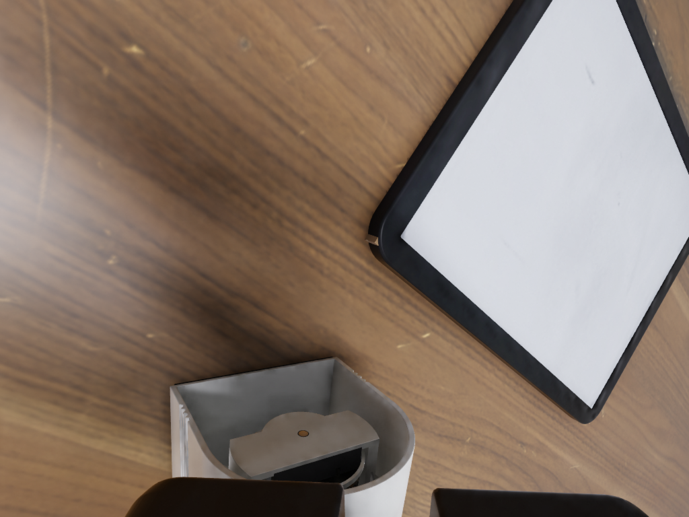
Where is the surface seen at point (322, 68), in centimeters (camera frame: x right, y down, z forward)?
(-0.9, -8.0, 20.0)

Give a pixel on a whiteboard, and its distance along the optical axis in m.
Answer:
(502, 186), 0.260 m

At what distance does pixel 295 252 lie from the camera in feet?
0.701

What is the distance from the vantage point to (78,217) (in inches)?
6.53

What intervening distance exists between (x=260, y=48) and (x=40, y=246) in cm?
10.7

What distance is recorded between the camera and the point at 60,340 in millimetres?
172

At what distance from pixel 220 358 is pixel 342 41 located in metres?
0.145

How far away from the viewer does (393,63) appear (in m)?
0.217

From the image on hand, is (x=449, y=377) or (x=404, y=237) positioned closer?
(x=404, y=237)

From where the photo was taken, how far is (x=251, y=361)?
215 millimetres

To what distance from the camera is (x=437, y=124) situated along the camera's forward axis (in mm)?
232

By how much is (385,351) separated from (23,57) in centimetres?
19.7

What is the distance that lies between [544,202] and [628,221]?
98mm

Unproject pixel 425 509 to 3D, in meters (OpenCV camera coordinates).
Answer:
(0.052, 0.161, 0.307)

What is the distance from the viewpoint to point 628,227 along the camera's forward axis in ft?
1.106

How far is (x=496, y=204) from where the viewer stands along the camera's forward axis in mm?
260

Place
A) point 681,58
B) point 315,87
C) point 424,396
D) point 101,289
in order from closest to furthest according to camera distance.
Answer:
point 101,289 < point 315,87 < point 424,396 < point 681,58

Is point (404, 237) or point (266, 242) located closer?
point (266, 242)
